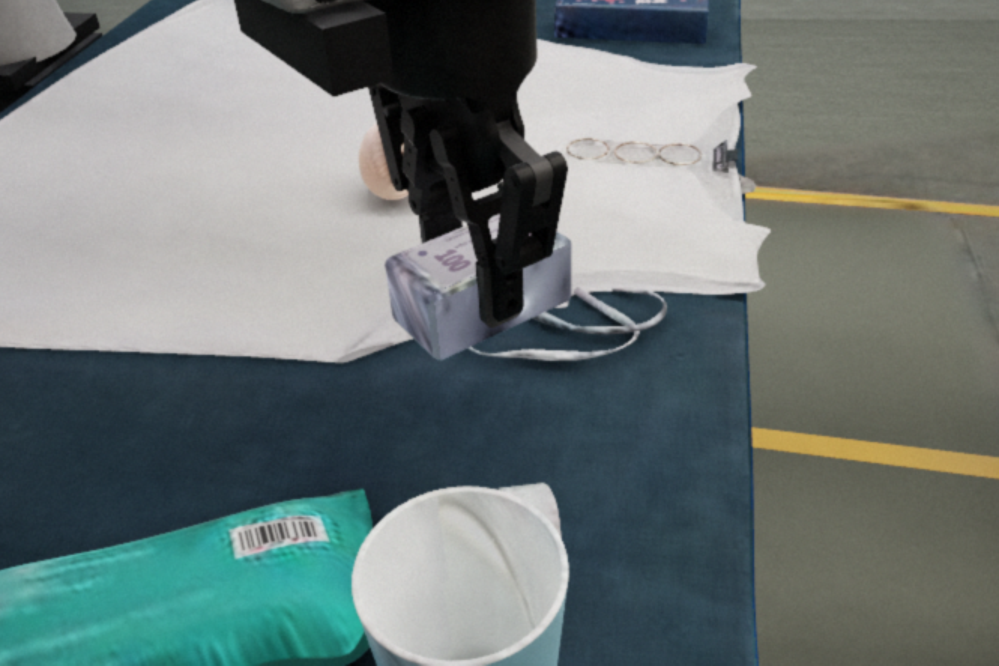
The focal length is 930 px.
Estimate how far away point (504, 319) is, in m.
0.460
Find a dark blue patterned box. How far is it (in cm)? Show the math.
Pixel: (655, 17)
Opposite edges: (554, 14), (707, 19)
Span in the image = sqrt((707 - 554)^2 + (19 - 14)^2) = 153 px
Actual span: about 15.7 cm
Distance from the camera = focal length * actual span / span in the image = 930 * 15.7 / 153 = 95.4 cm
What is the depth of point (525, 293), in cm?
47.7
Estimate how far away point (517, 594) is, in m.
0.385
